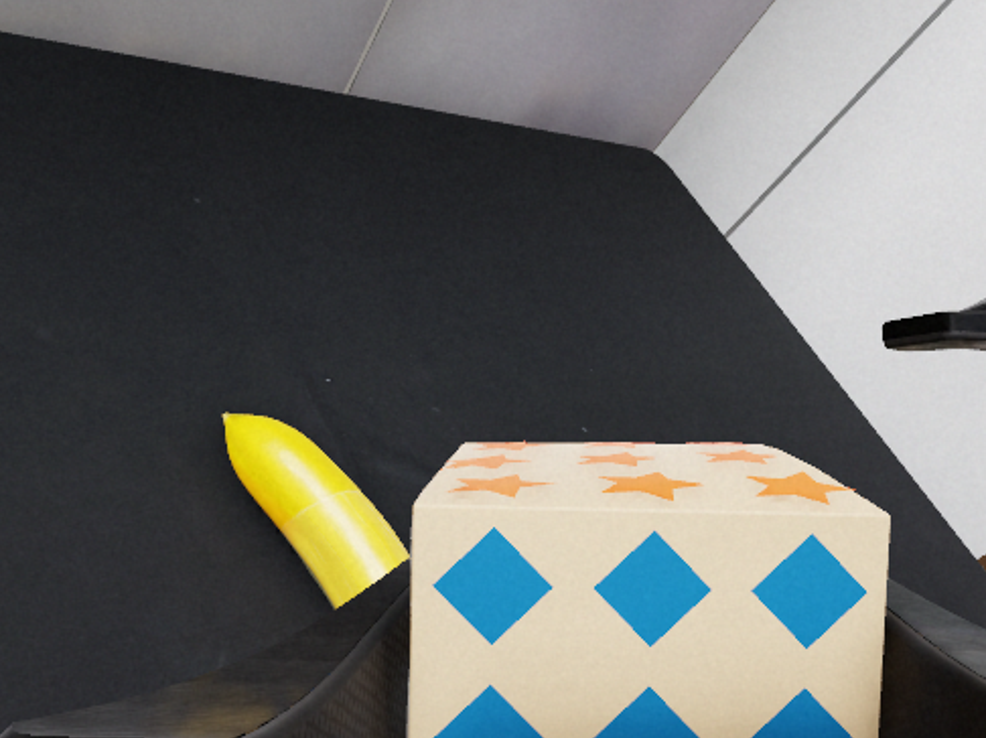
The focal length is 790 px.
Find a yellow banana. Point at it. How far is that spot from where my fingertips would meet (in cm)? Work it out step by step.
Where the fingertips would meet: at (622, 602), depth ≈ 12.7 cm
Yellow banana: at (268, 463), depth ≈ 33.0 cm
Forward = object depth - fingertip depth = 33.0 - 12.7 = 20.3 cm
Right of the fingertips ≈ -14.0 cm
Down from the fingertips ≈ -0.2 cm
Total distance = √(forward² + right² + down²) = √(20.3² + (-14.0)² + (-0.2)²) = 24.7 cm
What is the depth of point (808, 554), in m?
0.092
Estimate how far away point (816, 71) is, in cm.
77.6
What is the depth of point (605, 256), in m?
0.672
